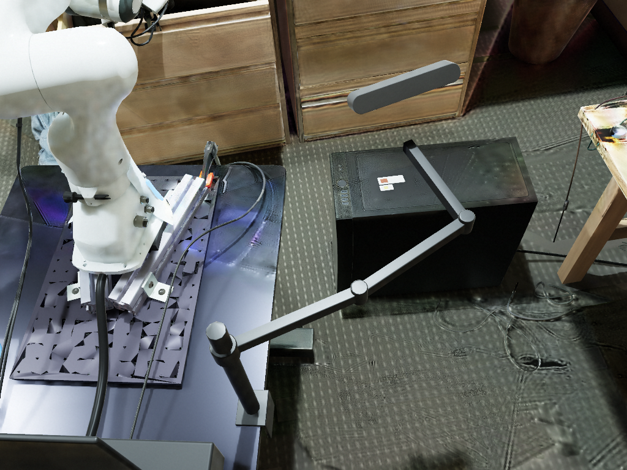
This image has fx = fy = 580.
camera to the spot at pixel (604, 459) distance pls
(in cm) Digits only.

158

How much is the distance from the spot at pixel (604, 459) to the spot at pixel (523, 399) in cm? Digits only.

25

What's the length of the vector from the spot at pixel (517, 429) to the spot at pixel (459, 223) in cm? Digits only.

105

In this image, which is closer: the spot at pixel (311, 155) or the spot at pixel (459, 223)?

spot at pixel (459, 223)

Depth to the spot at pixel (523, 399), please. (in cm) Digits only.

168

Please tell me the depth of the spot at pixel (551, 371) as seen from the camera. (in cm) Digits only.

173

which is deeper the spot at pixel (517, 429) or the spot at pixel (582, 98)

spot at pixel (582, 98)

